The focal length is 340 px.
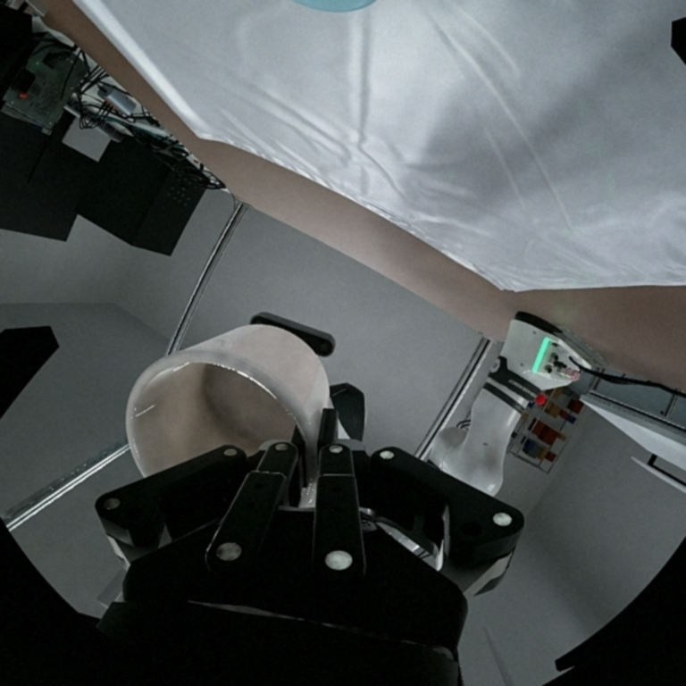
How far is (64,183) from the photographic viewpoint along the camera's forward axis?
870 mm

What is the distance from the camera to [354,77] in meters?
0.233

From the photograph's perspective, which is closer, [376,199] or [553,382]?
[376,199]

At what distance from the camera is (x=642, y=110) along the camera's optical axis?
0.342ft

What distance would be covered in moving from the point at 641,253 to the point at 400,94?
25.6 cm

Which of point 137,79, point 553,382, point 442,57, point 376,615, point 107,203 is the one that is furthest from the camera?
point 107,203

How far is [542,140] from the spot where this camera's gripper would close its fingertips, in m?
0.250

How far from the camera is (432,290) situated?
1.062 metres

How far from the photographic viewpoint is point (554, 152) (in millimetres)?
194

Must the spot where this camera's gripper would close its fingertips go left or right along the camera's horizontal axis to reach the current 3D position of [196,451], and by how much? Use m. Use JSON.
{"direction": "left", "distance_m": 0.075}

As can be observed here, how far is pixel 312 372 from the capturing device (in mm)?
180

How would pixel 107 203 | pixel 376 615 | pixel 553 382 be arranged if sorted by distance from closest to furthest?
1. pixel 376 615
2. pixel 553 382
3. pixel 107 203

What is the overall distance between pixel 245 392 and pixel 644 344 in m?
0.552

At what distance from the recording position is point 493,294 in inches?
27.13

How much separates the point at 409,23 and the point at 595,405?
5.345 feet

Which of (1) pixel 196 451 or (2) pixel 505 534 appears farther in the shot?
(1) pixel 196 451

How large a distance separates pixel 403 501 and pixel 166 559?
0.284 feet

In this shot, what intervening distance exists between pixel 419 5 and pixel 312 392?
0.232 meters

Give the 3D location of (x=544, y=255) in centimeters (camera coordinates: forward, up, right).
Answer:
(36.2, 10.9, 24.9)

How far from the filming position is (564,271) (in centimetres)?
36.6

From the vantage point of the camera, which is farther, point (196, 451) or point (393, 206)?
point (393, 206)

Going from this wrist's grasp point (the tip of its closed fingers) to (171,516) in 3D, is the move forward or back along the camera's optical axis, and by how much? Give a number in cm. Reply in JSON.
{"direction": "back", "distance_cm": 6.5}

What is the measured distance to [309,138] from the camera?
1.314ft

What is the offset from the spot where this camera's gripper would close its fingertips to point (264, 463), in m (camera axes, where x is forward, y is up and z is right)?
(-0.057, 0.001, -0.015)

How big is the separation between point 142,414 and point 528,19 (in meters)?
0.283

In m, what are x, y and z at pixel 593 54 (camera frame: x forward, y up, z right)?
(0.096, 0.149, 0.129)

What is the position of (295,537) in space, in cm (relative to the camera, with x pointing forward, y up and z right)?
(7.9, -5.1, -1.2)
